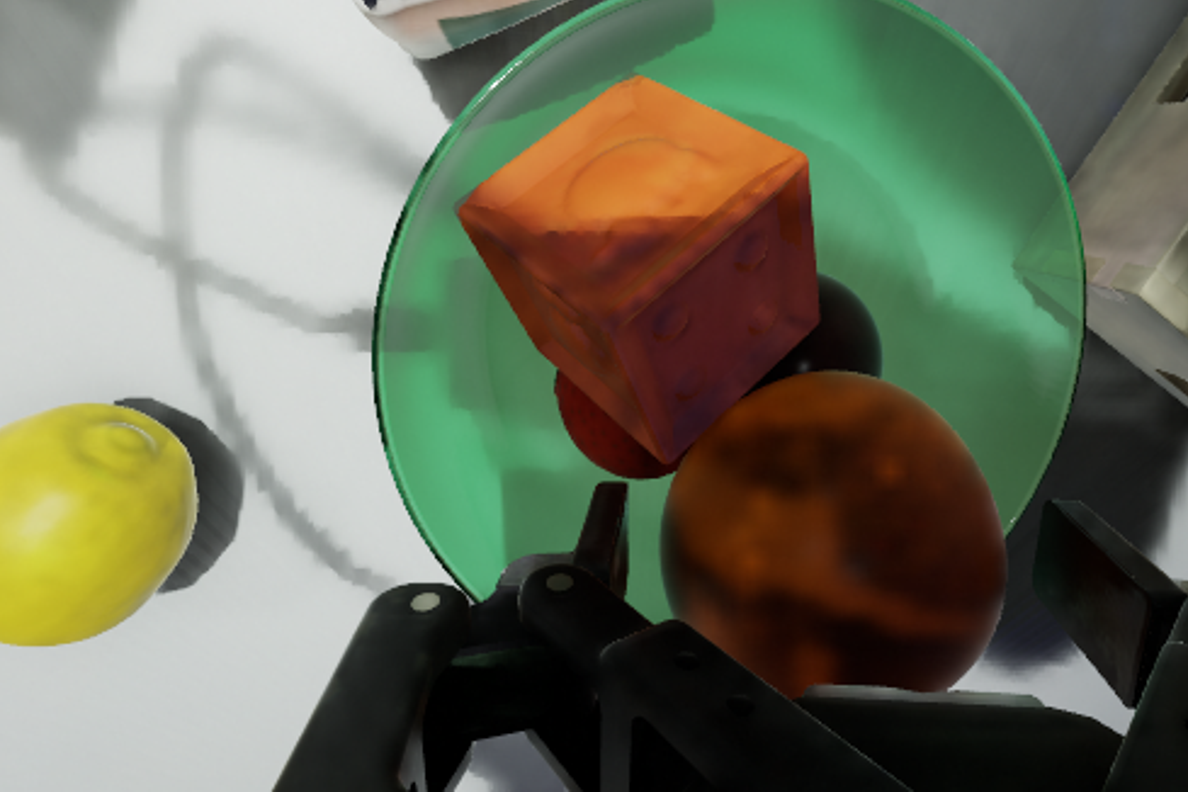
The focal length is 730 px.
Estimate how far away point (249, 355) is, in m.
0.207
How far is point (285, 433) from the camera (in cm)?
21.5
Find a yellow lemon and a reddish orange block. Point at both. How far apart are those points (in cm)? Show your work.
Yellow lemon: at (42, 559), depth ≈ 15.9 cm
Reddish orange block: at (693, 280), depth ≈ 14.3 cm
Difference in the image plane ≈ 15.3 cm
Depth difference = 15.9 - 14.3 = 1.6 cm
Distance = sqrt(difference in the image plane^2 + depth difference^2) = sqrt(15.3^2 + 1.6^2) = 15.4 cm
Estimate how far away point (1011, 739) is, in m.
0.085
